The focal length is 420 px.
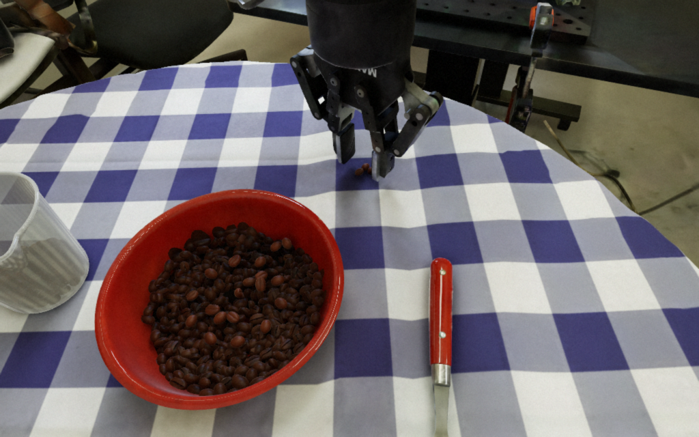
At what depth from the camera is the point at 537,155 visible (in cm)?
41.7

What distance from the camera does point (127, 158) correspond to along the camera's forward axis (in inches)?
17.31

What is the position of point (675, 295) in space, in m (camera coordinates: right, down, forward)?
(0.249, 0.059, 0.322)

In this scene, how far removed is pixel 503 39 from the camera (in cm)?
48.9

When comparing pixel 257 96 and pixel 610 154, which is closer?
pixel 257 96

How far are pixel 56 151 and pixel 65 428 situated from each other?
29.8 centimetres

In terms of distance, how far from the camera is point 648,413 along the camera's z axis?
0.896 feet

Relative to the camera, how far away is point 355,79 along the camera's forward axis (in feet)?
1.055

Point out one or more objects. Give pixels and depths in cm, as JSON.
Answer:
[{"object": "spoon", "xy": [443, 341], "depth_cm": 29.6}, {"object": "red bowl", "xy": [123, 335], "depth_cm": 27.7}]

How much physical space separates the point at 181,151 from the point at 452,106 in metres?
0.297

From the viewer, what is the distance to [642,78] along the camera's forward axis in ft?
1.433

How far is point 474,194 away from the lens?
0.391 m

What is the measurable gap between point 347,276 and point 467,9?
1.222ft

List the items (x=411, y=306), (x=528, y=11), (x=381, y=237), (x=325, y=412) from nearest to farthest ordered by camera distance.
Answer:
(x=325, y=412) → (x=411, y=306) → (x=381, y=237) → (x=528, y=11)

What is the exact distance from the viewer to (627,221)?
1.197 feet

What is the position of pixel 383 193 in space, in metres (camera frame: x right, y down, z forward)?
(0.032, -0.023, 0.396)

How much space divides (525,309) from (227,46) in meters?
1.971

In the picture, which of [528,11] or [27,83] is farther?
[27,83]
